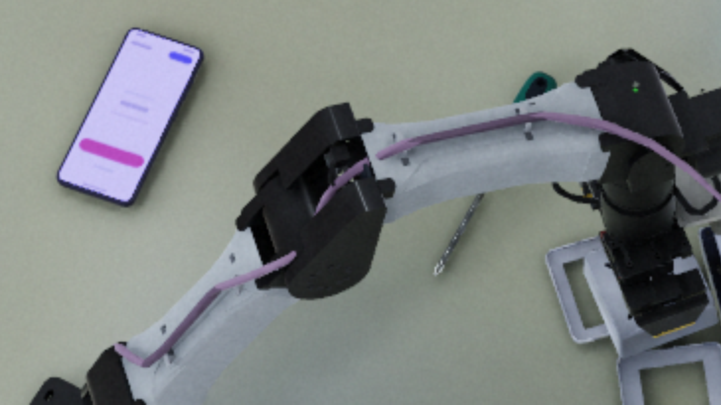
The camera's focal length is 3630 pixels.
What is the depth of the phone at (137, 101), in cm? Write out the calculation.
Real span ≈ 16.0 cm
Edges: (90, 197), (170, 37)
Span in pixels = √((170 - 90)² + (197 - 37)²) = 179 px
Depth = focal length × real span / span in pixels = 3630 × 16.0 / 179 = 324.5 cm
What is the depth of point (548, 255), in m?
2.992
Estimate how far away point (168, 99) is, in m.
3.080
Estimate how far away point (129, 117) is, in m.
3.074
